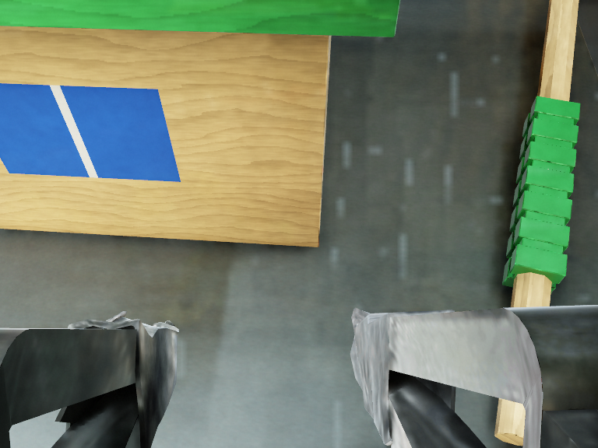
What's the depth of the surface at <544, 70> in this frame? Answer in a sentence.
From the lens, the surface at <544, 70> is about 26.0 centimeters away.

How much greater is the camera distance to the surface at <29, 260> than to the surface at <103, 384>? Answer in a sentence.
Depth-wise, the surface at <29, 260> exceeds the surface at <103, 384> by 14.1 centimeters.

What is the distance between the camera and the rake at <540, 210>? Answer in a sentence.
The rake at <540, 210> appears at a camera distance of 22.2 centimeters.

